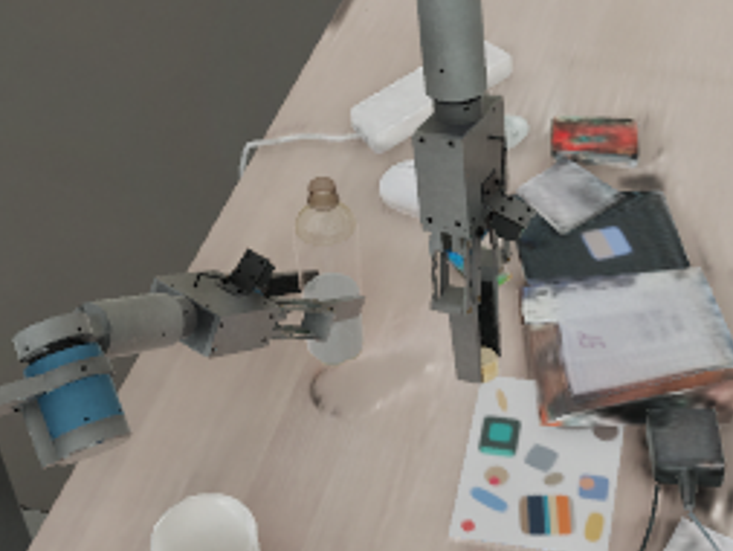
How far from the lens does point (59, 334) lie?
1060 mm

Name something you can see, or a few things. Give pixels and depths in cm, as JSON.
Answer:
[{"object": "small black charger", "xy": [696, 448], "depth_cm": 131.1}, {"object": "grey square slab", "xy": [586, 195], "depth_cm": 159.7}, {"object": "clear bottle", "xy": [337, 247], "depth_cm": 129.8}, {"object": "colourful sticker sheet", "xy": [546, 494], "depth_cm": 131.8}]

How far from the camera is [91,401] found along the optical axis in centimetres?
105.2

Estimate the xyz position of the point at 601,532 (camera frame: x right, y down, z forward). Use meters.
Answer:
(0.217, 0.236, 1.283)

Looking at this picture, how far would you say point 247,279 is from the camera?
1.248 m

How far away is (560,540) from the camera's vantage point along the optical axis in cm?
127.9

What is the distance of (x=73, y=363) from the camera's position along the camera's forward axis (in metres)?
1.052

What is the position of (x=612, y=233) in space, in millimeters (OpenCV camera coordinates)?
(279, -48, 1559)

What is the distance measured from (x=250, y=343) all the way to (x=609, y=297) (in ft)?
1.442

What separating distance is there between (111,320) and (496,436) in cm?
43.9

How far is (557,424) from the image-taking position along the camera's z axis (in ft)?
4.513

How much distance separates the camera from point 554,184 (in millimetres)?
1615

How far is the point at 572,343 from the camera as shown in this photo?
4.672ft

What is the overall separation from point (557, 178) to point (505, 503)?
460mm
